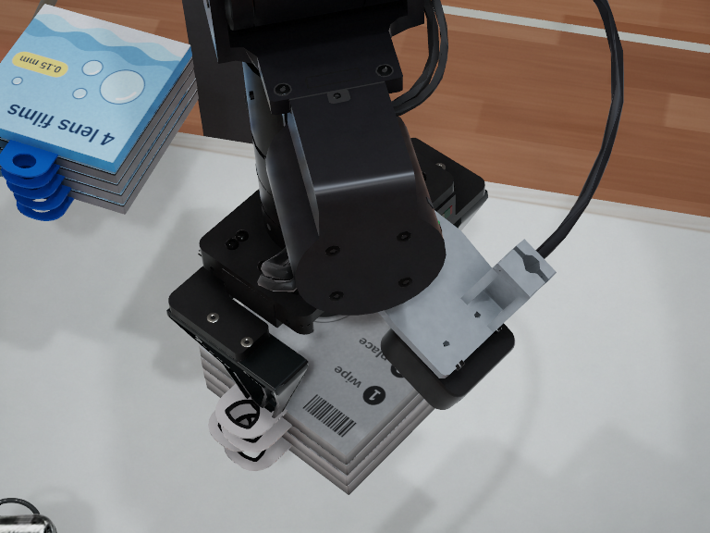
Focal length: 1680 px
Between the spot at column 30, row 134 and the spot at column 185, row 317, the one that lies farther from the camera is the spot at column 30, row 134.
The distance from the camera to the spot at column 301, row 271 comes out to 61 centimetres.
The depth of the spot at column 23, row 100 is 90 centimetres.
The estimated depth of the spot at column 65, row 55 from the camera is 92 centimetres.
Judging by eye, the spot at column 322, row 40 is 63 centimetres from the camera.
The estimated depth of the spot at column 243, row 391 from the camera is 79 centimetres.
